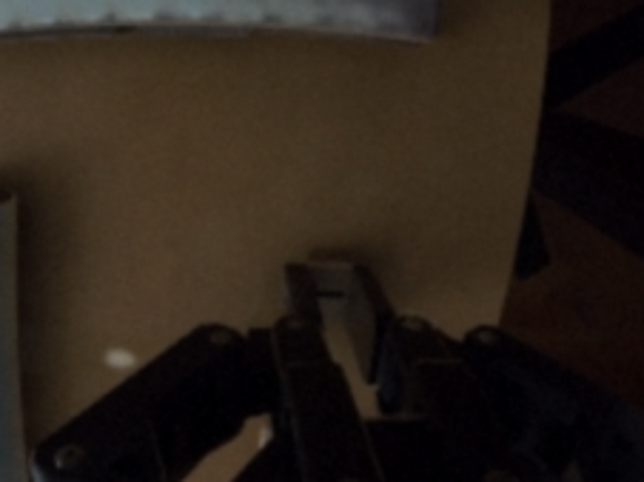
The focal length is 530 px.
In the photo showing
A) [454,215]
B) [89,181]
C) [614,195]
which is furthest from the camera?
[614,195]

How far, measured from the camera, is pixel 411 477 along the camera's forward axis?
84 millimetres

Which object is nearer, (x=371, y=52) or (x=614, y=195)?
(x=371, y=52)

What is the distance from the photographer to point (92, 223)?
157 mm

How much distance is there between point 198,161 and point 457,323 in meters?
0.109

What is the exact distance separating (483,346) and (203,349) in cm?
6.6

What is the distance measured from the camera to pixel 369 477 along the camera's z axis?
0.248 feet

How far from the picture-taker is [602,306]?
114.8 centimetres

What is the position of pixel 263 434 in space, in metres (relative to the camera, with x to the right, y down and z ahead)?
(-0.021, 0.073, 0.192)

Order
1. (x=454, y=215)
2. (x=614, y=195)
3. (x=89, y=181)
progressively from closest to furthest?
1. (x=89, y=181)
2. (x=454, y=215)
3. (x=614, y=195)

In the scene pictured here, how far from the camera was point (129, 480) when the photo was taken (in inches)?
2.89

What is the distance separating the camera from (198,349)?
111 mm

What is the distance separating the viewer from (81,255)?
160mm

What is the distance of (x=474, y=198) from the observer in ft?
0.574

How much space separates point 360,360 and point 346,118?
0.235ft

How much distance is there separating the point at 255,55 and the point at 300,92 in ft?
0.056

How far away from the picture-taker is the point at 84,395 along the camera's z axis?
0.589 feet

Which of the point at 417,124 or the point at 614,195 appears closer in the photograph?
the point at 417,124

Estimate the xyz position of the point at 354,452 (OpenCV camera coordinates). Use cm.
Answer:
(0.6, 3.3, 8.1)

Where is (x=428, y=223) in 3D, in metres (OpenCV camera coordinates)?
(0.036, -0.006, 0.176)

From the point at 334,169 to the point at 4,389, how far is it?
0.132 metres

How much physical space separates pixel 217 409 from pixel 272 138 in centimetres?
8.1
